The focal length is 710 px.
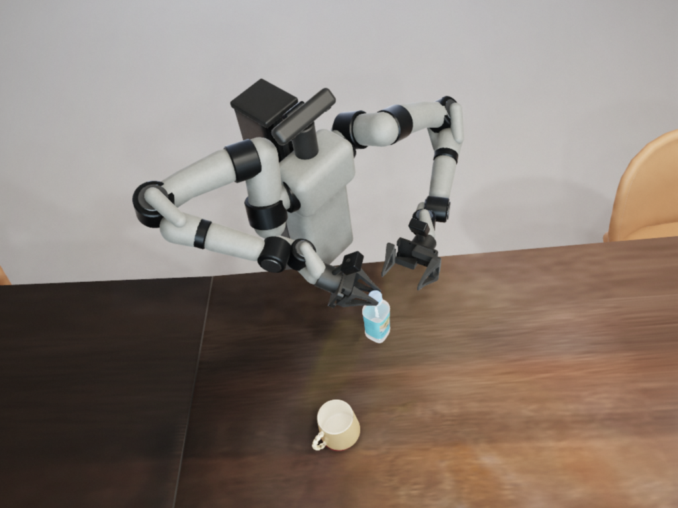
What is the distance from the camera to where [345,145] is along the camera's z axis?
171.5 cm

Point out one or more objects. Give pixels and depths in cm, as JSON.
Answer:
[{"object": "clear water bottle", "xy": [381, 323], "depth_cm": 162.4}, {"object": "cream mug", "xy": [342, 421], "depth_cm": 164.3}]

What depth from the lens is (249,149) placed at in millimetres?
1587

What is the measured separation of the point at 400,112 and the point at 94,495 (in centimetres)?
114.5

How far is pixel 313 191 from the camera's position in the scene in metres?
1.68

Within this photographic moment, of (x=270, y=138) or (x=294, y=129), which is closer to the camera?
(x=294, y=129)

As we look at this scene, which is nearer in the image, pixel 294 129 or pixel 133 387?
pixel 294 129

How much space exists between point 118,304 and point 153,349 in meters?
0.19

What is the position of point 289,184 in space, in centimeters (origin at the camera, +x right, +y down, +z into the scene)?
(-11.8, -16.4, 167.1)

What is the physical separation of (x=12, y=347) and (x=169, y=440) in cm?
53.5

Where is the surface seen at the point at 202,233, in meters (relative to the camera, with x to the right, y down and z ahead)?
(-0.289, -0.044, 1.509)

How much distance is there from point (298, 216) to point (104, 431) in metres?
0.70

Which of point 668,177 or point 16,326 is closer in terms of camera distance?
point 16,326

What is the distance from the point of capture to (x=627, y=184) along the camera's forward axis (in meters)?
2.06

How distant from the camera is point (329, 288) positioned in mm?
1549

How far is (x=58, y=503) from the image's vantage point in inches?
63.14

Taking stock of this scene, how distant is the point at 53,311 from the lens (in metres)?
1.92

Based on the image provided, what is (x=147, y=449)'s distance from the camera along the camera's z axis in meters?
1.66
